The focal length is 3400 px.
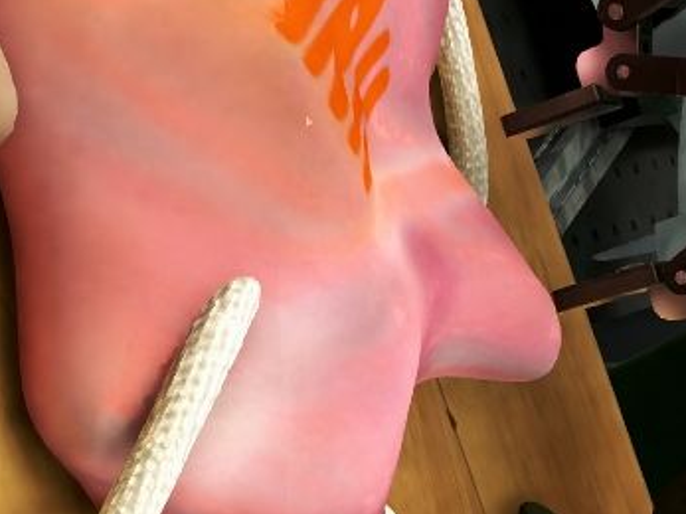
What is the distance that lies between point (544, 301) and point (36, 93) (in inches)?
7.89

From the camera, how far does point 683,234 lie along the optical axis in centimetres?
140.3

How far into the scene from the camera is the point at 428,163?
1.000 metres

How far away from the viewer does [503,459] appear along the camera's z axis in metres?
1.133

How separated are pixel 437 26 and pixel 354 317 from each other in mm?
144

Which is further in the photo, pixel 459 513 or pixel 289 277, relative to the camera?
pixel 459 513

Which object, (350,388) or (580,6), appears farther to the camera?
(580,6)

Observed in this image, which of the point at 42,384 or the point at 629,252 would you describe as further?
the point at 629,252

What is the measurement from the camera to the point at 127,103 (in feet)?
2.881

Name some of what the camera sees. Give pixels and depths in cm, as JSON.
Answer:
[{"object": "white rope", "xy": [196, 364], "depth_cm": 86.4}]

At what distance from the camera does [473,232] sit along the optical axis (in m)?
1.000

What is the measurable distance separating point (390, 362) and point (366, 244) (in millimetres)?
33

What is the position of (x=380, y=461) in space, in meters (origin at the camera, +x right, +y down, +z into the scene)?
(0.010, 0.055, 0.914)

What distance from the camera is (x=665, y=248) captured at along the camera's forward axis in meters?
1.404

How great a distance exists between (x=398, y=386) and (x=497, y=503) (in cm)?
20.8

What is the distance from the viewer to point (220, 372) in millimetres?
867

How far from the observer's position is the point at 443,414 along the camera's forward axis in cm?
110.3

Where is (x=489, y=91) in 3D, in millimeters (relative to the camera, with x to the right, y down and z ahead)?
(52, -59, 1218)
